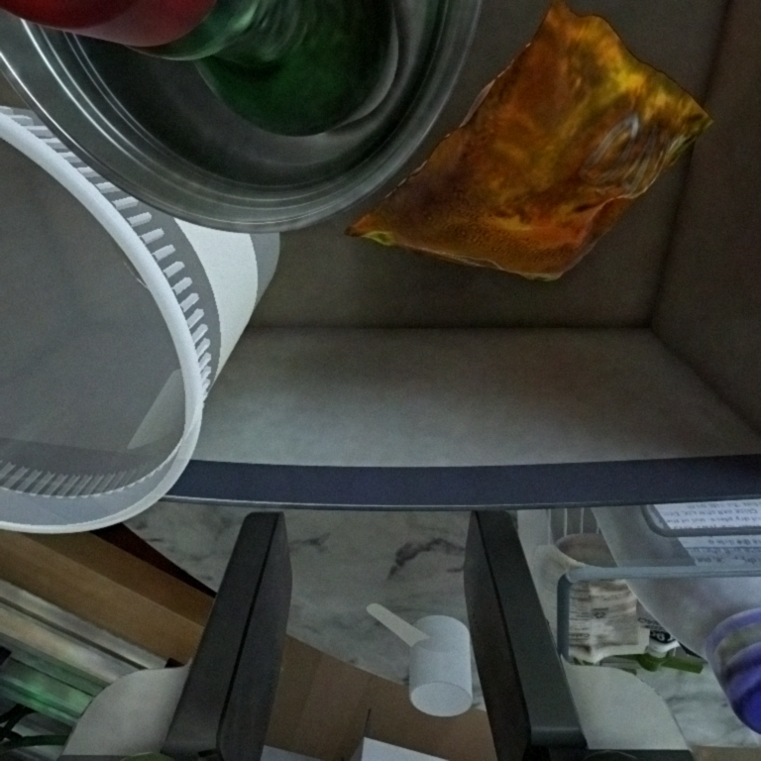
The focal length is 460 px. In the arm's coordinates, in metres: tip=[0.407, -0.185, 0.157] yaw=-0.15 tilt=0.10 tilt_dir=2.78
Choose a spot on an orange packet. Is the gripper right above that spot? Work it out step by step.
Orange packet: pixel (558, 97)
Spot straight below the gripper: (412, 295)
Offset right in the picture: about 0.033 m
Offset up in the picture: about 0.078 m
Picture right, in the arm's axes = (cos(yaw), sin(yaw)) = (cos(-0.15), sin(-0.15)) = (0.989, -0.149)
Picture up, in the arm's axes = (-sin(yaw), cos(yaw)) = (0.149, 0.989)
Move = offset right * picture right + offset up * picture up = 0.033 * (0.989, -0.149) + 0.078 * (0.149, 0.989) = (0.044, 0.072) m
Goal = tip + move = (0.407, -0.185) + (0.044, 0.072) = (0.451, -0.113) m
Length of the move = sqrt(0.044^2 + 0.072^2) = 0.084 m
Lined up (within 0.02 m)? 0.084 >= 0.02, so no
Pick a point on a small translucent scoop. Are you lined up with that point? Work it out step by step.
Small translucent scoop: pixel (439, 657)
Spot straight below the gripper: (412, 295)
Offset right in the picture: about 0.027 m
Offset up in the picture: about -0.251 m
Picture right, in the arm's axes = (cos(yaw), sin(yaw)) = (cos(-0.15), sin(-0.15)) = (0.989, -0.149)
Picture up, in the arm's axes = (-sin(yaw), cos(yaw)) = (0.149, 0.989)
Move = offset right * picture right + offset up * picture up = 0.027 * (0.989, -0.149) + (-0.251) * (0.149, 0.989) = (-0.011, -0.252) m
Goal = tip + move = (0.407, -0.185) + (-0.011, -0.252) = (0.396, -0.437) m
Length of the move = sqrt((-0.011)^2 + (-0.252)^2) = 0.252 m
Lined up (within 0.02 m)? 0.252 >= 0.02, so no
